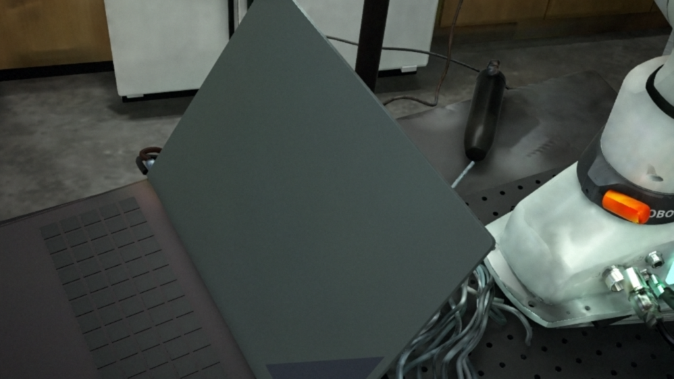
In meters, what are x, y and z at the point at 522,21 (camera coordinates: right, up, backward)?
(0.555, 0.504, -2.642)

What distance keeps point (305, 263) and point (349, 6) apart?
1668 mm

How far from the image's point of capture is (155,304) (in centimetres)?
76.8

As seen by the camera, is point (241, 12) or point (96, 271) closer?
point (96, 271)

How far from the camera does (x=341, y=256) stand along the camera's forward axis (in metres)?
0.675

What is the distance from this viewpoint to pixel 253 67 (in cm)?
77.6

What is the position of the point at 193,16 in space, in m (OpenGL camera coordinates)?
(-0.358, 0.432, -2.205)

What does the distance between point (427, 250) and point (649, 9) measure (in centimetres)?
232.0

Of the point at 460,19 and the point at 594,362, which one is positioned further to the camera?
the point at 460,19

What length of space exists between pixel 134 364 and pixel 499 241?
421 mm

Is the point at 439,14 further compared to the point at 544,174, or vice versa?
the point at 439,14

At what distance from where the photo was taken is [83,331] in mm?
744

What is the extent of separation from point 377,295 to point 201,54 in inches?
68.84

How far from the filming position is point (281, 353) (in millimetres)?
707

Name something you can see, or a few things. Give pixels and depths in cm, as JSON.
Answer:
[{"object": "black cylinder", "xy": [489, 97], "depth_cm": 113.3}]

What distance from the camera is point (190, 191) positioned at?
0.817 meters

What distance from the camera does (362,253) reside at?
660 mm

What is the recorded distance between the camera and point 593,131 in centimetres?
116.0
